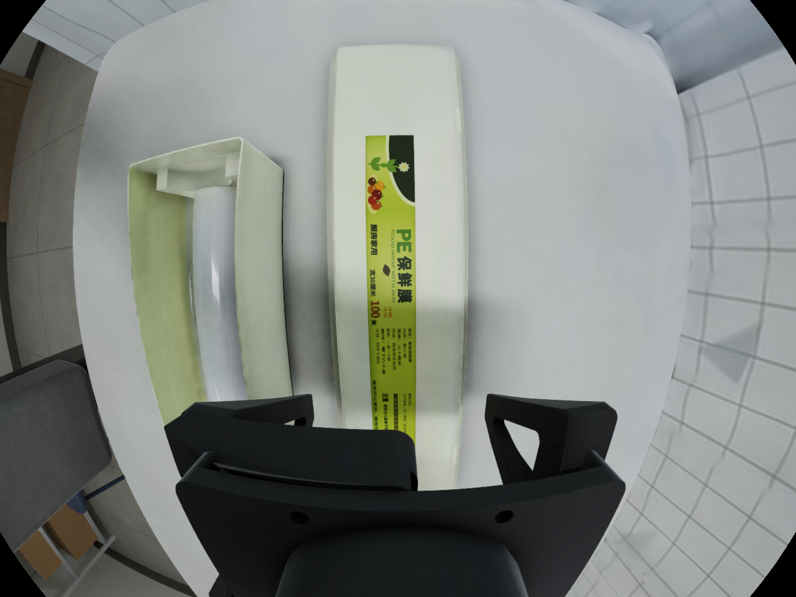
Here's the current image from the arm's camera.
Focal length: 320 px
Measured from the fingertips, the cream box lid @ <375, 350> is 2 in away.
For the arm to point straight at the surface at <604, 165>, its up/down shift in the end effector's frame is 6 in up.
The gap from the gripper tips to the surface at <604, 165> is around 9 in.
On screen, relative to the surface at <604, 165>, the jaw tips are lower.
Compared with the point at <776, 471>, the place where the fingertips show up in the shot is higher.
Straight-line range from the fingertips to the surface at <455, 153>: 6 in.
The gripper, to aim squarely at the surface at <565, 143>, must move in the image up.
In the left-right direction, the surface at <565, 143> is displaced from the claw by 5 in to the right.
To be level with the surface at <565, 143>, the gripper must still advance 3 in.
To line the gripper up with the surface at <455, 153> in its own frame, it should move 1 in to the right and 5 in up.
